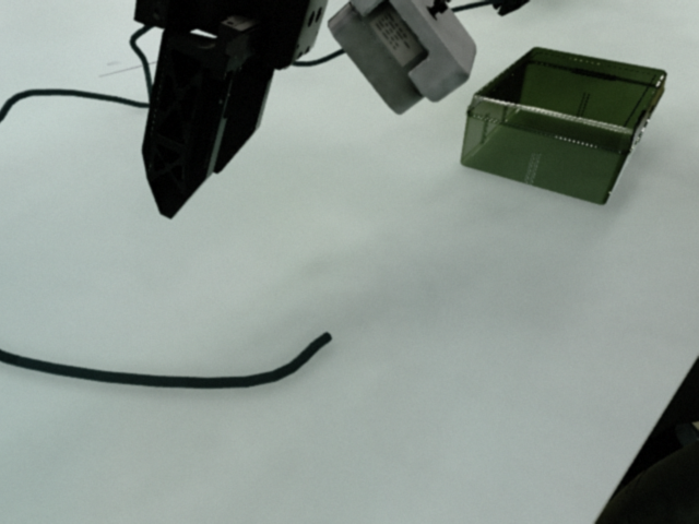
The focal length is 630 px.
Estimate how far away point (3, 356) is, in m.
0.305
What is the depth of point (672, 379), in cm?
31.2
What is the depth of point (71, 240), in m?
0.399
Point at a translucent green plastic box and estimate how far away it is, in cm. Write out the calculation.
Position in the image: (580, 153)
Endpoints: (475, 92), (639, 140)
Apparent span = √((639 − 475)² + (140 − 92)²) = 171 px
True span ≈ 11.5 cm
Distance = focal length × true span / apparent span = 630 × 11.5 / 171 = 42.4 cm
